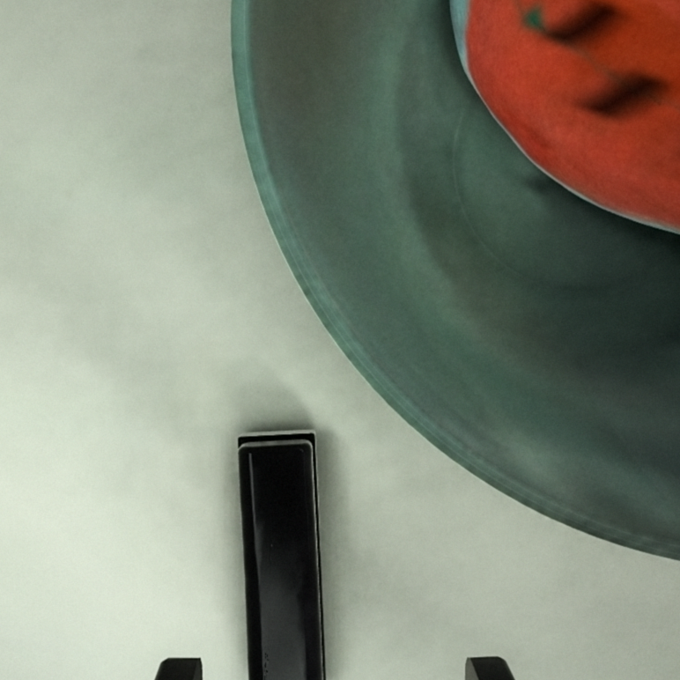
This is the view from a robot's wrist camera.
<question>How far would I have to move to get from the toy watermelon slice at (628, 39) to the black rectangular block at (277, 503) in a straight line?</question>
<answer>roughly 12.5 centimeters</answer>
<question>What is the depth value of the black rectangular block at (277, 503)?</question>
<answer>roughly 17.6 centimeters</answer>
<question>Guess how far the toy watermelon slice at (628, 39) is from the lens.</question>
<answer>roughly 15.0 centimeters</answer>
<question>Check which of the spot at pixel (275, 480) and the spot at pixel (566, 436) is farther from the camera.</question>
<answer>the spot at pixel (275, 480)</answer>
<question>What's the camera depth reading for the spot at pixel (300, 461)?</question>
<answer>roughly 17.7 centimeters</answer>
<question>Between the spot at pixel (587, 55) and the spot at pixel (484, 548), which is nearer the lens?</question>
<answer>the spot at pixel (587, 55)</answer>
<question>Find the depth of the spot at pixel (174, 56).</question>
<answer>roughly 19.9 centimeters</answer>
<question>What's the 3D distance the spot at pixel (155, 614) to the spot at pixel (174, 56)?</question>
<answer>roughly 15.1 centimeters</answer>
